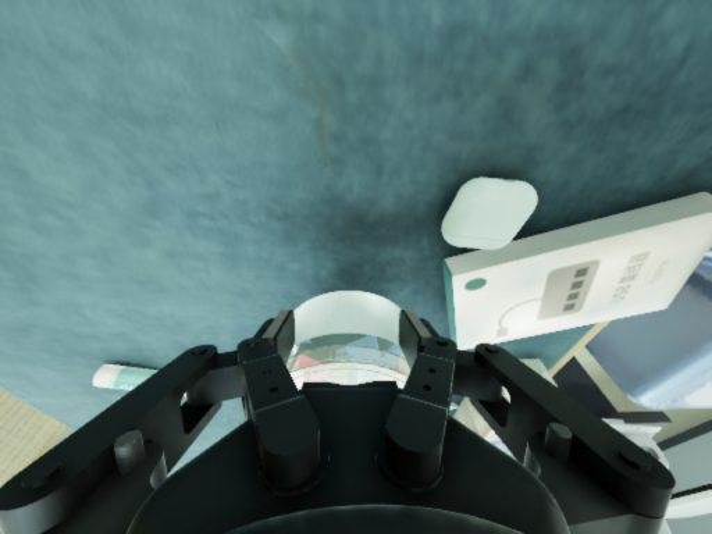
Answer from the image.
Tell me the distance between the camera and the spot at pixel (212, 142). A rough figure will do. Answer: Approx. 16 centimeters.
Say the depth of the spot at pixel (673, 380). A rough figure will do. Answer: Approx. 35 centimeters.
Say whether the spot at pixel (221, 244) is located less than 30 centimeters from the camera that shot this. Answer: Yep.
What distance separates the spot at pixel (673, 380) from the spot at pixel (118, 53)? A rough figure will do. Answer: Approx. 65 centimeters.
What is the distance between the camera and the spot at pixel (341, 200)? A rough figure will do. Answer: Approx. 18 centimeters.
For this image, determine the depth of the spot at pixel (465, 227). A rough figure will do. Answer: Approx. 18 centimeters.
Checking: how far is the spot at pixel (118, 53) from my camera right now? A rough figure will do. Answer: Approx. 13 centimeters.
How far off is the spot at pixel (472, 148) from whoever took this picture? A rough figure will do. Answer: Approx. 16 centimeters.
